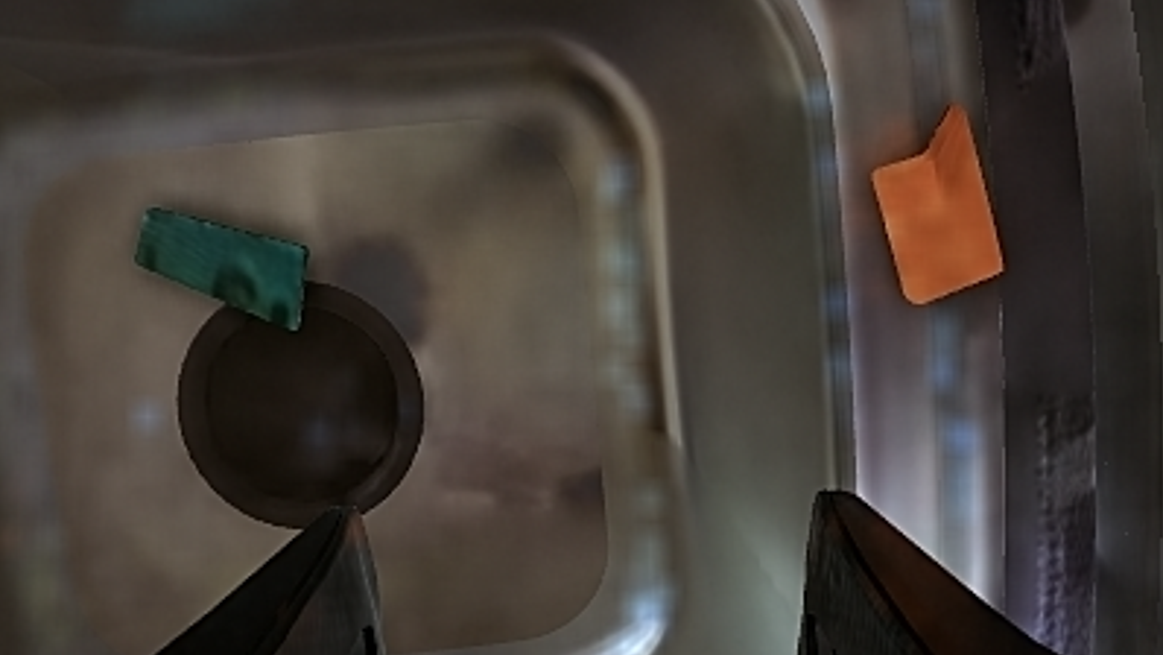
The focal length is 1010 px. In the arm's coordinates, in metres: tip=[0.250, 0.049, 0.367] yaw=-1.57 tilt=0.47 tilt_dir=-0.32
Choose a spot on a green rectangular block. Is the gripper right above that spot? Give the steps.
Green rectangular block: pixel (261, 285)
Where the gripper would land: (465, 308)
Offset right in the picture ≈ -0.079 m
Offset up in the picture ≈ 0.014 m
Picture right, in the arm's axes = (cos(yaw), sin(yaw)) = (cos(-1.57), sin(-1.57)) = (0.001, -1.000)
Picture up, in the arm's axes = (-sin(yaw), cos(yaw)) = (1.000, 0.001)
Move = offset right · picture right + offset up · picture up = -0.079 · (0.001, -1.000) + 0.014 · (1.000, 0.001) = (0.014, 0.079) m
Target = tip + move = (0.250, 0.049) + (0.014, 0.079) = (0.264, 0.128) m
Length of the move = √(0.014² + 0.079²) = 0.080 m
Lined up (within 0.02 m)? 0.080 ≥ 0.02, so no
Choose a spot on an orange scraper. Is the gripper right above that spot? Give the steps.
Orange scraper: pixel (919, 214)
Where the gripper would land: (465, 308)
Offset right in the picture ≈ 0.106 m
Offset up in the picture ≈ 0.032 m
Picture right, in the arm's axes = (cos(yaw), sin(yaw)) = (cos(-1.57), sin(-1.57)) = (0.001, -1.000)
Picture up, in the arm's axes = (-sin(yaw), cos(yaw)) = (1.000, 0.001)
Move = offset right · picture right + offset up · picture up = 0.106 · (0.001, -1.000) + 0.032 · (1.000, 0.001) = (0.032, -0.106) m
Target = tip + move = (0.250, 0.049) + (0.032, -0.106) = (0.282, -0.057) m
Length of the move = √(0.032² + (-0.106)²) = 0.111 m
Lined up (within 0.02 m)? 0.111 ≥ 0.02, so no
